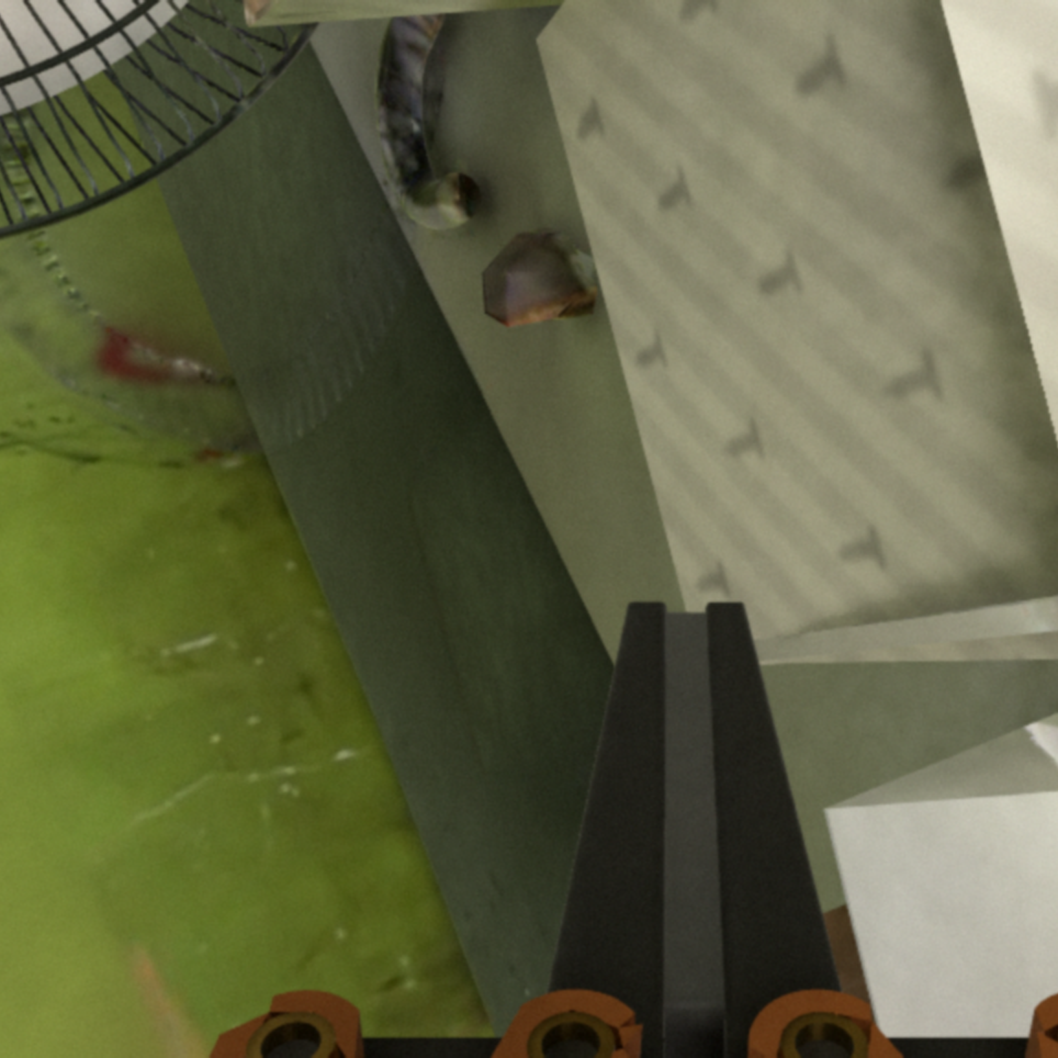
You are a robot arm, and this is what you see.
Operator: Could you tell me whether the small brown scrap would fit into a gap 9 cm wide? Reply YES or NO.
Robot: YES
Operator: From the camera, how far is the small brown scrap? Measure in centimeters. No need to be exact. Number only.
Robot: 47
